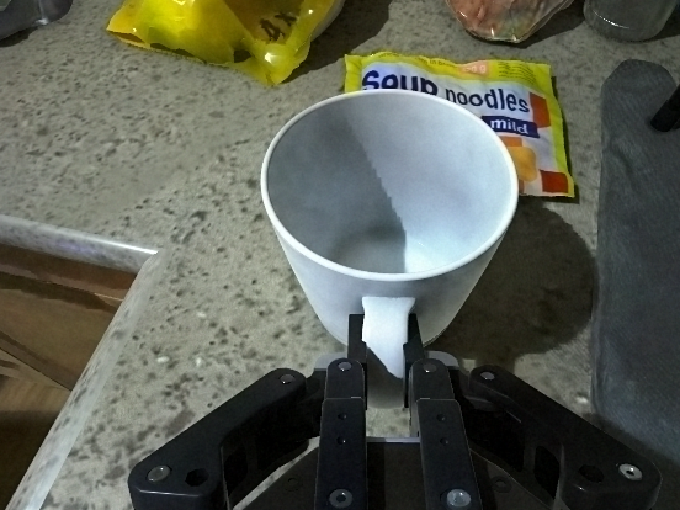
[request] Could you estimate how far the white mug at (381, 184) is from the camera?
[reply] Approximately 27.7 centimetres.
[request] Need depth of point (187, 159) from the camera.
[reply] I'd estimate 35.2 centimetres.
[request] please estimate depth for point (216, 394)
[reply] Somewhere near 26.3 centimetres.
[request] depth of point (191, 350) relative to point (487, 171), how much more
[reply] Around 5.2 centimetres, I think.
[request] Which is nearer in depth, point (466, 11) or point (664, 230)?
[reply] Point (664, 230) is closest.
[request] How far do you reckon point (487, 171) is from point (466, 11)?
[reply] Straight line: 24.1 centimetres.
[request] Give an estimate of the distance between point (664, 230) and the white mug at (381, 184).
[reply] My estimate is 17.6 centimetres.
